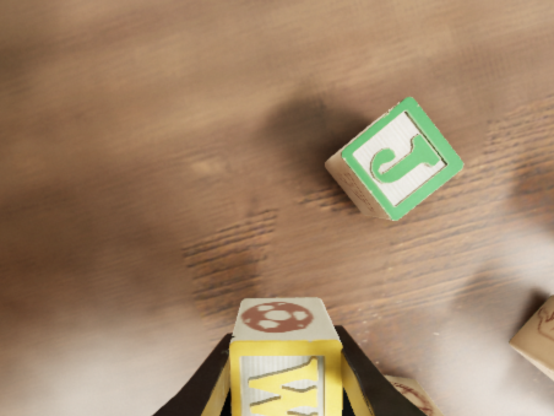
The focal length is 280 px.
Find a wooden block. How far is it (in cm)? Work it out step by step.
Location: (307, 389)
Opposite edges: (229, 369), (340, 369)
Size in pixels = 340 − 229 = 111 px
Real size ≈ 2.9 cm
Depth = focal length × real size ÷ size in pixels = 280 × 2.9 ÷ 111 = 7.3 cm
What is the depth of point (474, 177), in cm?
12.2
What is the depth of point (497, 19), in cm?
11.7
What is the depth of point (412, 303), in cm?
12.7
